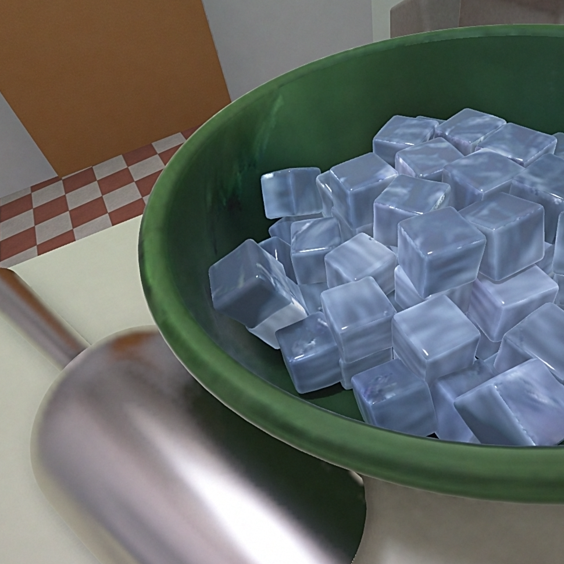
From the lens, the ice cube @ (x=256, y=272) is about 12.1 cm away.
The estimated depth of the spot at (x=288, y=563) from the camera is 9.2 cm.
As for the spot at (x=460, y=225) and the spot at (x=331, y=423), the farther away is the spot at (x=460, y=225).
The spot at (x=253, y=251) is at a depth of 12.7 cm.
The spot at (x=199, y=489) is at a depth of 10.4 cm.
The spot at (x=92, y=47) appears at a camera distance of 164.6 cm.
